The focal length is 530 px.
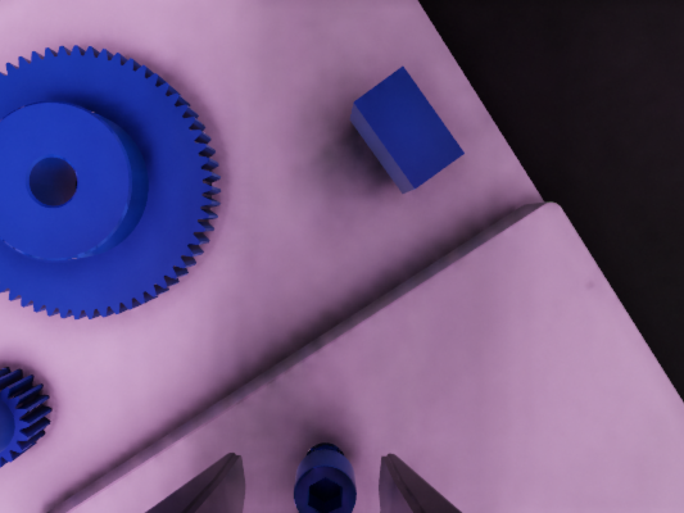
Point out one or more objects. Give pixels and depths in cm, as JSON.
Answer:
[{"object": "blue disc gear", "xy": [125, 148], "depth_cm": 10.9}, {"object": "blue block", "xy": [394, 140], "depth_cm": 10.4}, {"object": "small blue peg", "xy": [325, 475], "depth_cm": 10.5}]

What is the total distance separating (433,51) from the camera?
129 mm

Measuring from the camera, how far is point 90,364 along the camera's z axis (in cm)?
13.2

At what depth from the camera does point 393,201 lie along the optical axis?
13.1 centimetres

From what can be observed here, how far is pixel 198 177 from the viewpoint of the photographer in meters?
0.119

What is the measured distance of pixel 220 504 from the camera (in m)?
0.084

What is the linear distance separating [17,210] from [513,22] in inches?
4.95

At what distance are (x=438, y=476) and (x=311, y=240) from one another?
0.206 ft

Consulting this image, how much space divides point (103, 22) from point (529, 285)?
0.389ft

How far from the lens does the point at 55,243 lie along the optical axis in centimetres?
10.9

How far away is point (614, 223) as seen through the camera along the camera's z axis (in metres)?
0.140

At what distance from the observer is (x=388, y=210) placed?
0.131m

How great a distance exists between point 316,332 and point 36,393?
2.82 inches

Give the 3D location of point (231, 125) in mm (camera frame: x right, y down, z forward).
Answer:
(-27, -32, 129)

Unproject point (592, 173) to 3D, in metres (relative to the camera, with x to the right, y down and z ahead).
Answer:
(0.065, -0.021, 0.139)

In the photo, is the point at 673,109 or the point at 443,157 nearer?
the point at 443,157
